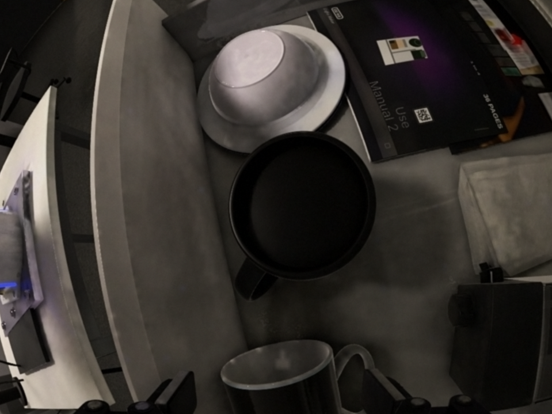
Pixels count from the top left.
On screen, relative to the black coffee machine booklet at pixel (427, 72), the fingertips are lower.
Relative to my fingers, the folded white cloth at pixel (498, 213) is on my right.
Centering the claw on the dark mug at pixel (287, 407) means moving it 0.006 m to the right and 0.031 m down.
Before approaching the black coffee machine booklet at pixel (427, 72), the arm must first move 0.148 m to the right and 0.243 m up.
